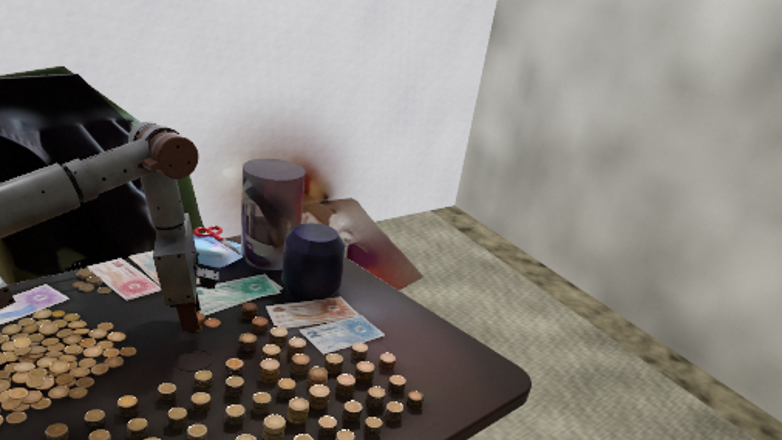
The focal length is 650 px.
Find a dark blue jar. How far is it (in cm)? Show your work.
Pixel: (317, 263)
Endpoints: (309, 300), (317, 224)
Size in the image = sqrt((317 - 309)**2 + (300 - 224)**2) = 76 px
Real size ~ 14.3 cm
Distance = focal length * real size / size in the image = 650 * 14.3 / 76 = 122.3 cm
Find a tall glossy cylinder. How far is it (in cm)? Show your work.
Pixel: (265, 209)
Endpoints: (272, 159), (272, 269)
Size in the image = 269 - 159 = 110 px
Real size ~ 21.3 cm
Distance = focal length * real size / size in the image = 650 * 21.3 / 110 = 125.9 cm
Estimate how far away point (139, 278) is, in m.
1.180
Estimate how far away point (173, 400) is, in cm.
91.8
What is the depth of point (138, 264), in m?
1.228
